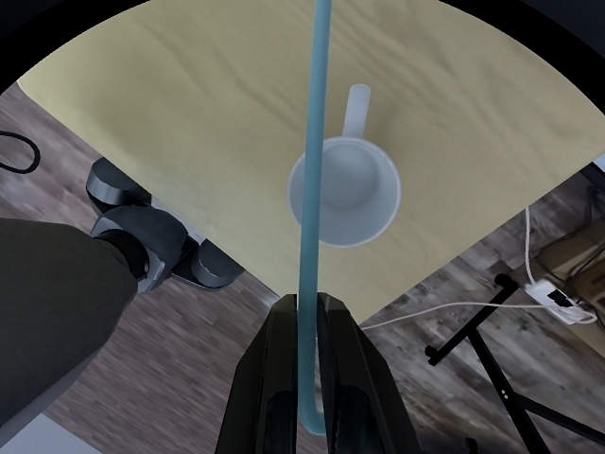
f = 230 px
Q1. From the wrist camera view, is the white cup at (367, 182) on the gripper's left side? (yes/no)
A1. no

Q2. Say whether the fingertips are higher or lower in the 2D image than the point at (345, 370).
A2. The fingertips are higher in the 2D image.

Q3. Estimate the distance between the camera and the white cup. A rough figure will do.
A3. Maybe 27 centimetres.

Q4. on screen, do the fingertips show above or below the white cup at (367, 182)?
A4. In the picture, the fingertips are below the white cup at (367, 182).

